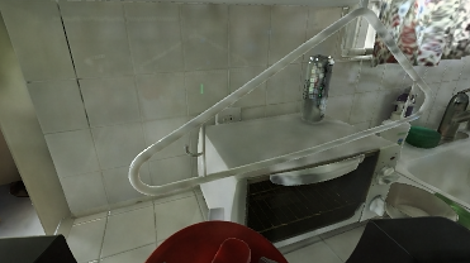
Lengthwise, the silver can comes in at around 165 mm.
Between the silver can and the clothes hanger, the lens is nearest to the clothes hanger.
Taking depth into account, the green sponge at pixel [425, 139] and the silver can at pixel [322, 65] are 638 mm apart.
